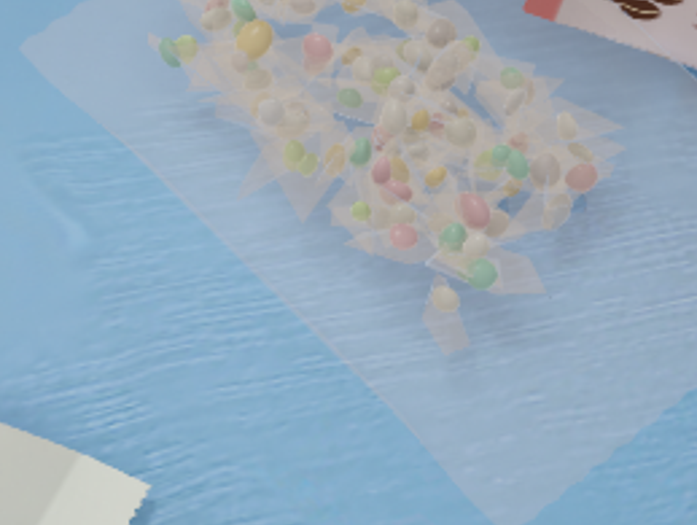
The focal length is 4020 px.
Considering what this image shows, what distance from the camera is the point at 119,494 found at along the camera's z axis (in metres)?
0.771

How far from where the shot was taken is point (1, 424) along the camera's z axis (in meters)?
0.771

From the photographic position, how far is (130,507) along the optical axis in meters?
0.770

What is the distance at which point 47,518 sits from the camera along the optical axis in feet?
2.513

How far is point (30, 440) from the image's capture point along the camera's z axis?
0.771 metres
